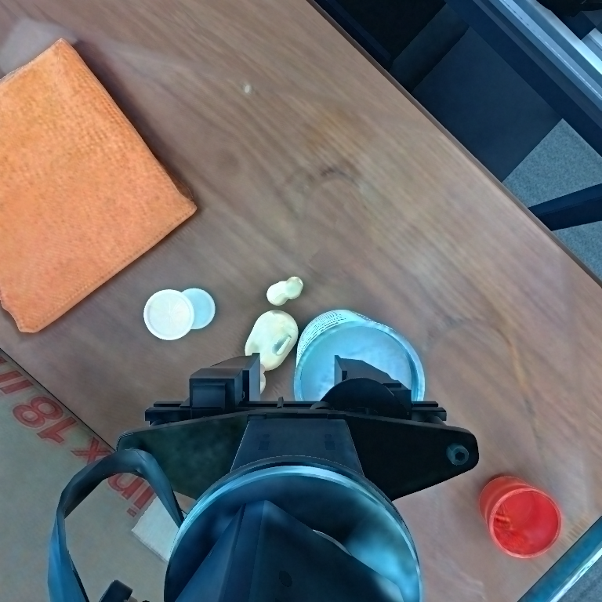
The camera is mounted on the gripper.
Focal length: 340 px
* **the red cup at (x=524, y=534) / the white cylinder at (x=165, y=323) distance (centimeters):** 28.3
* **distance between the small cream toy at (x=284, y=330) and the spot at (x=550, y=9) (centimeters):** 28.3
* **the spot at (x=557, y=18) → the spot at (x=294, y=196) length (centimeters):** 22.3
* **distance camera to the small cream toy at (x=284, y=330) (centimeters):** 22.1
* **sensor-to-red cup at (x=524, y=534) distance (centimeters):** 24.1
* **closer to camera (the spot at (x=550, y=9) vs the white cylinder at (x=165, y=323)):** white cylinder at (x=165, y=323)
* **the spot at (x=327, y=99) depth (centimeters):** 24.0
